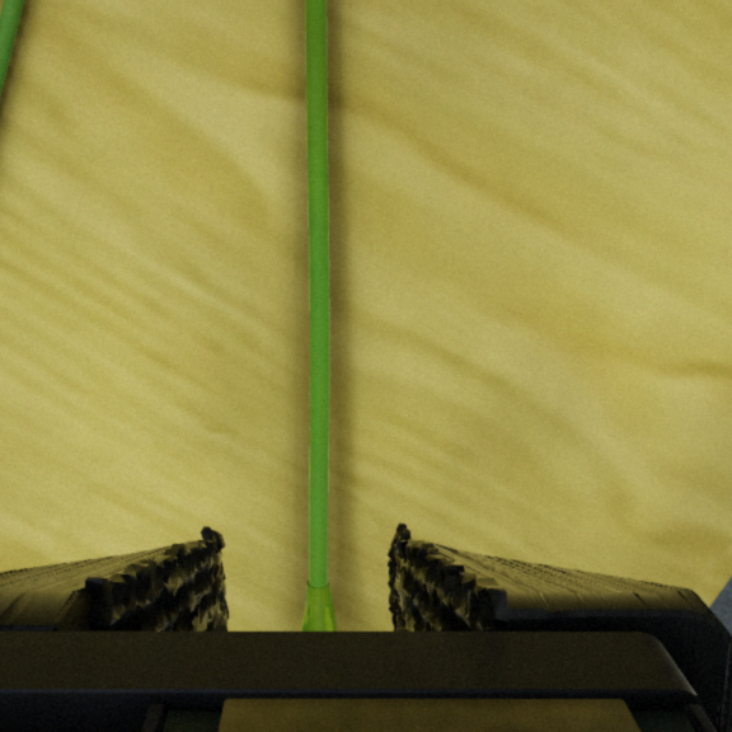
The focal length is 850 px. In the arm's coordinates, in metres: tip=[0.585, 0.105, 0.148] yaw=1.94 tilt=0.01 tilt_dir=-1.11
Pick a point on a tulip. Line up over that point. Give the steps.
Tulip: at (318, 219)
Spot straight below the gripper: (318, 438)
Offset right in the picture ≈ 0.000 m
Offset up in the picture ≈ 0.058 m
Picture right, in the arm's axes = (cos(yaw), sin(yaw)) = (cos(1.94), sin(1.94)) = (-0.361, 0.933)
Picture up, in the arm's axes = (-sin(yaw), cos(yaw)) = (-0.933, -0.361)
Move = offset right · picture right + offset up · picture up = 0.000 · (-0.361, 0.933) + 0.058 · (-0.933, -0.361) = (-0.054, -0.021) m
New position = tip + move = (0.585, 0.105) + (-0.054, -0.021) = (0.531, 0.084) m
Distance to move = √((-0.054)² + (-0.021)²) = 0.058 m
Already lined up (within 0.02 m)? 0.058 ≥ 0.02, so no
